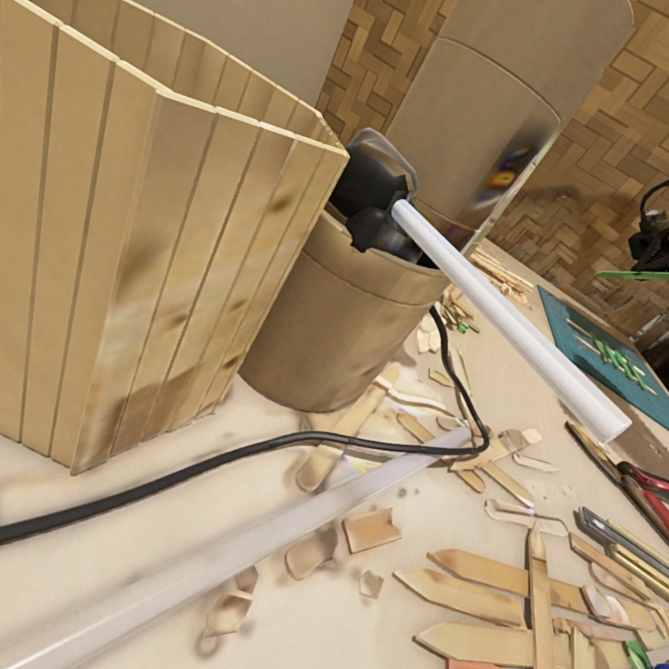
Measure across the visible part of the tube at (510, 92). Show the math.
Actual size ≈ 7.9 cm
Endpoints: (437, 37), (557, 128)
Apparent size = √((557 − 437)² + (128 − 37)²) = 151 px
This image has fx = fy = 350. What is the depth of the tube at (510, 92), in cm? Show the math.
Depth = focal length × actual size ÷ apparent size = 350 × 7.9 ÷ 151 = 18.3 cm
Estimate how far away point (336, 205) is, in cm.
12.3
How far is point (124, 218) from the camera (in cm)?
6.3
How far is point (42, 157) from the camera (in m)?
0.06
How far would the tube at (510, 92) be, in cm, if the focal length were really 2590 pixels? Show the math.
Depth = focal length × actual size ÷ apparent size = 2590 × 7.9 ÷ 151 = 135.5 cm
